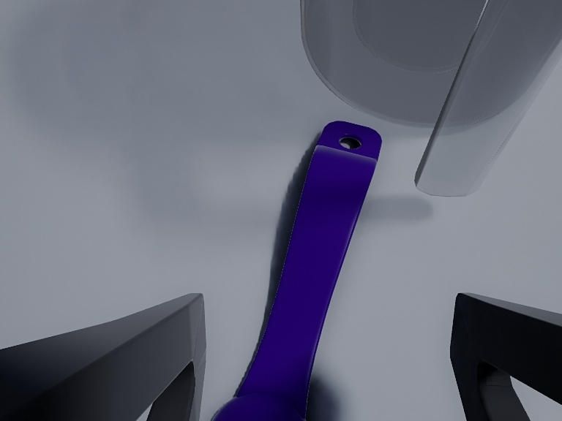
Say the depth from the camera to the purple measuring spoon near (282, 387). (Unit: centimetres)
The estimated depth of the purple measuring spoon near (282, 387) from the camera is 13.8 centimeters.
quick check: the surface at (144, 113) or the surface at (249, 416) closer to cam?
Between the surface at (144, 113) and the surface at (249, 416), the one more in the foreground is the surface at (249, 416).
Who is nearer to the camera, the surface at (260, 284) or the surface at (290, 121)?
Measured from the camera, the closer of the surface at (260, 284) and the surface at (290, 121) is the surface at (260, 284).
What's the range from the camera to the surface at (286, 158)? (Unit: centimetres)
The distance from the camera to the surface at (286, 158) is 17.2 centimeters.
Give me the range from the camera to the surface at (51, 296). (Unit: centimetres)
From where the picture was taken, the surface at (51, 296) is about 15.1 centimeters away.
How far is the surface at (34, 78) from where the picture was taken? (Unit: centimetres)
From the viewpoint of this photo, the surface at (34, 78) is 18.7 centimeters away.
